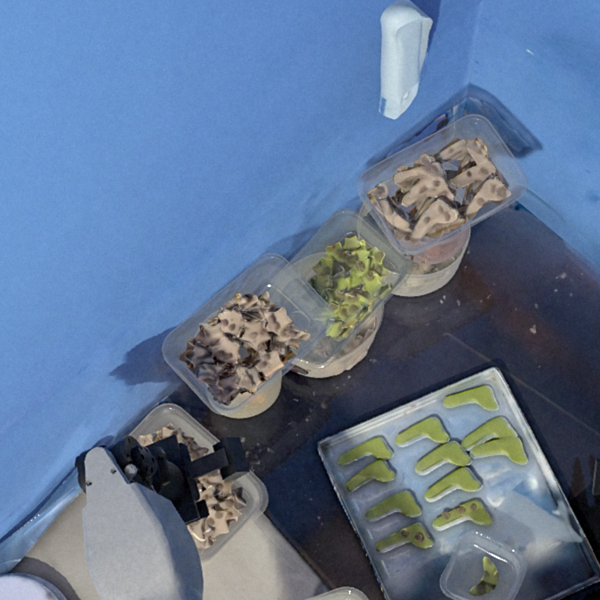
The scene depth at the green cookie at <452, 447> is 7 feet.
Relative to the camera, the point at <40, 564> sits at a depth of 6 feet.
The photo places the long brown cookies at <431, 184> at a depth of 6 feet.
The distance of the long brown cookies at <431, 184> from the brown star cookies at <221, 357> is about 1 foot.
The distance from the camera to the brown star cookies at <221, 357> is 6 feet.
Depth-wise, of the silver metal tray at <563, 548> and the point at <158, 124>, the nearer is the point at <158, 124>.
